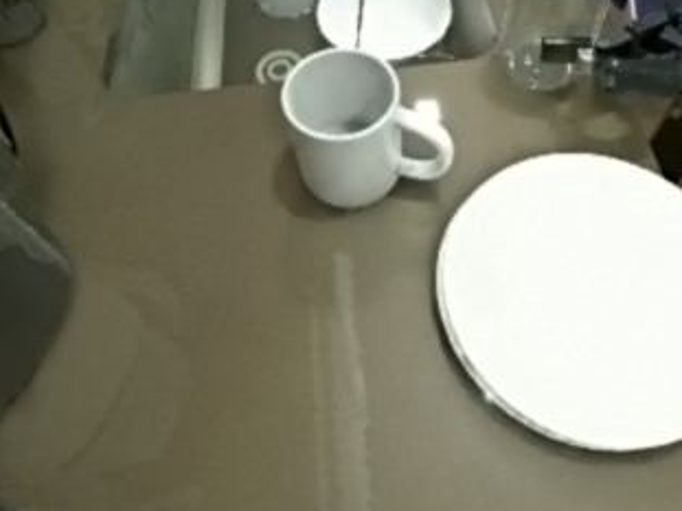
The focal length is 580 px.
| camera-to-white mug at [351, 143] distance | 37.3cm |
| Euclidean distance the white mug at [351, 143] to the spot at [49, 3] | 42.1cm |
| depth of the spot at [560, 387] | 37.5cm |
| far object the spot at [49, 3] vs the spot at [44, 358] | The spot at [49, 3] |
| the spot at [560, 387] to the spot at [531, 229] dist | 10.9cm |
